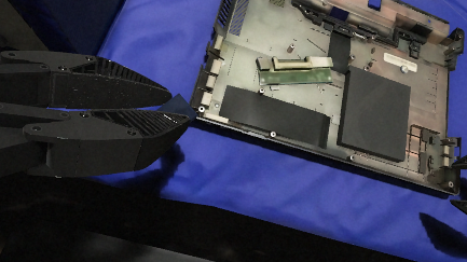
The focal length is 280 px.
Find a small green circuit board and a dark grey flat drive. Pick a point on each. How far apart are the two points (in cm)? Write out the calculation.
Small green circuit board: at (268, 73), depth ≈ 32.7 cm
Dark grey flat drive: at (378, 112), depth ≈ 34.1 cm
Gap in the image plane ≈ 13.9 cm
Depth gap = 34.1 - 32.7 = 1.4 cm
Distance = √(gap in the image plane² + depth gap²) = √(13.9² + 1.4²) = 14.0 cm
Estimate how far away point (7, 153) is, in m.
0.123
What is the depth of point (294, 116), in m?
0.321
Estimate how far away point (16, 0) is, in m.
0.199
